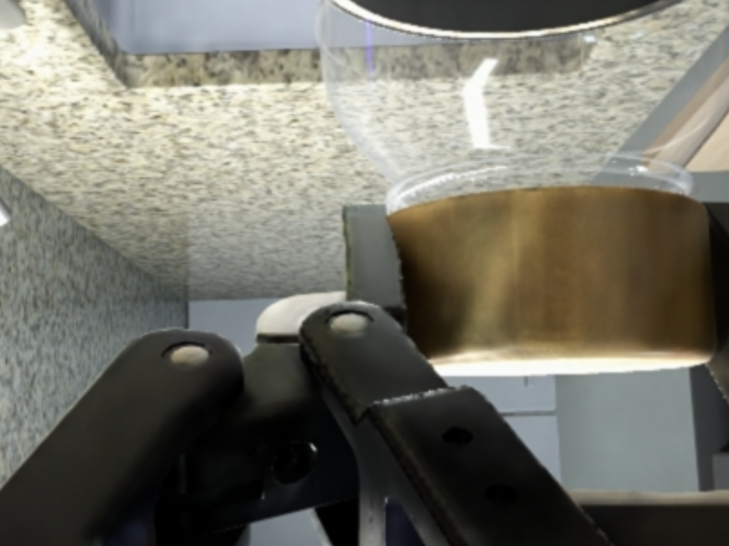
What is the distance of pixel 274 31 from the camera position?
89.5 cm

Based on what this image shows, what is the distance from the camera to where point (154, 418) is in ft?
0.35

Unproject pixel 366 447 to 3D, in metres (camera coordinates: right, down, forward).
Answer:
(0.000, 0.017, 0.102)

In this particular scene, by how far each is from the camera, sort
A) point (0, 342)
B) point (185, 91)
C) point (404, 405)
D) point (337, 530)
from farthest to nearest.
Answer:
point (0, 342) → point (185, 91) → point (337, 530) → point (404, 405)

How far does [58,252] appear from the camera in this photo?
128.4cm

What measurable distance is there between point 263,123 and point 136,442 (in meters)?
0.89

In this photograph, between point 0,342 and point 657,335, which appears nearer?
point 657,335

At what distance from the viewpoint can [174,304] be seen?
6.773ft

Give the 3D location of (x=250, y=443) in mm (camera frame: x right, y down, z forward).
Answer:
(-13, 19, 117)

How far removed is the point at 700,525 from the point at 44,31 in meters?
0.72

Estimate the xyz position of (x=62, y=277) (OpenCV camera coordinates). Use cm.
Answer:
(-37.3, 0.6, 129.7)

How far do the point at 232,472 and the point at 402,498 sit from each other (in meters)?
0.03

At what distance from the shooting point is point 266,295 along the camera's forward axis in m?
2.14

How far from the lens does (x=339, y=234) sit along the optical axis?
1.52 meters

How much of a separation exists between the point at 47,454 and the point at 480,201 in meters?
0.07

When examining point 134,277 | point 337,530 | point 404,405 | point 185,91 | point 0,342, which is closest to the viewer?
point 404,405

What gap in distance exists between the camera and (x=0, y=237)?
42.46 inches

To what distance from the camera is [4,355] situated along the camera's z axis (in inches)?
42.51

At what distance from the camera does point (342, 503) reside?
0.13m

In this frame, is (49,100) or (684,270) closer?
(684,270)

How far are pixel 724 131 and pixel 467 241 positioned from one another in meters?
1.14

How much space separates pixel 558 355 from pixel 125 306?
5.098ft

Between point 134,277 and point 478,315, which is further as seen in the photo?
point 134,277
